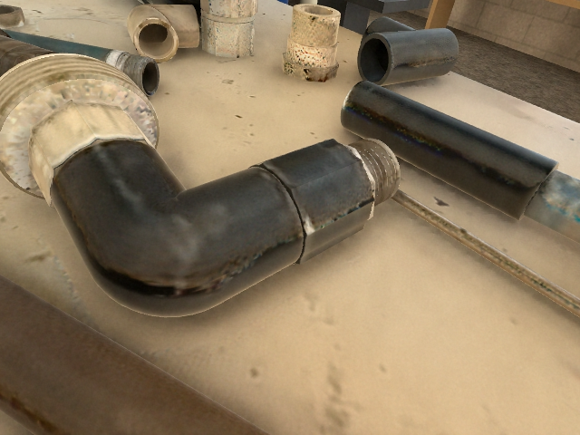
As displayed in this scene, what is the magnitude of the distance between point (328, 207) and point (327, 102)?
0.14m

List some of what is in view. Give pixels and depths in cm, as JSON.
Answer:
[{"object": "cream pipe fitting", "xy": [303, 46], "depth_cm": 24.3}, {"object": "dark grey tee fitting", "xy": [401, 48], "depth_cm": 23.8}, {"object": "cream elbow fitting", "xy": [149, 36], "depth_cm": 27.0}]

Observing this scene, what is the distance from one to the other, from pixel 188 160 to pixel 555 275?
15.7cm

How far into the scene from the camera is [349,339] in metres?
0.11

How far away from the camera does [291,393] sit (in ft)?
0.32

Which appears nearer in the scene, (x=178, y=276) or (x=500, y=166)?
(x=178, y=276)

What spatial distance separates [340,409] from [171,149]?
13.2cm

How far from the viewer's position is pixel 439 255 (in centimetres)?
14.0

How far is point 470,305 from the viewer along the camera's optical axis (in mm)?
123

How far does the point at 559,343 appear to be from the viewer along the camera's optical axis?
4.55 inches

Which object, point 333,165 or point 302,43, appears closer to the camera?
point 333,165

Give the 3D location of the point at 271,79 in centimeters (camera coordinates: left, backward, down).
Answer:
(1.2, -25.0, -9.2)

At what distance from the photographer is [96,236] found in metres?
0.09

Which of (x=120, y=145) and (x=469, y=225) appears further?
(x=469, y=225)

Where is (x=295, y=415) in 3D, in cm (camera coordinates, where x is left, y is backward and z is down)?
(-0.2, -9.3, 4.9)

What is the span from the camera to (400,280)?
0.13 meters

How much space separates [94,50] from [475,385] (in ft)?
0.75

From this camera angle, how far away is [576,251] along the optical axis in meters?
0.15
